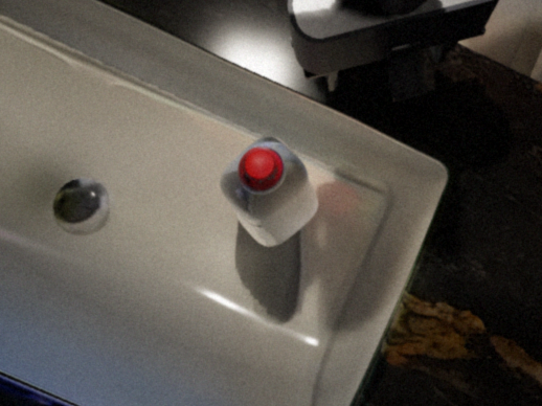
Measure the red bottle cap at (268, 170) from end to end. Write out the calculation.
Real size: about 4.0 cm
Edges: (237, 170), (286, 170)
Apparent size = 286 - 237 = 49 px
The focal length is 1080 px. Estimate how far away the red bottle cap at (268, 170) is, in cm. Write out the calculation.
Depth = focal length * real size / apparent size = 1080 * 4.0 / 49 = 88.2 cm
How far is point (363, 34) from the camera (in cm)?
77.2
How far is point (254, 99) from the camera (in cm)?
107.3
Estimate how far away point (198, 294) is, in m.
1.107
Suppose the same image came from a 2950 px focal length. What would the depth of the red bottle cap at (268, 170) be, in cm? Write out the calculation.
Depth = focal length * real size / apparent size = 2950 * 4.0 / 49 = 240.8 cm
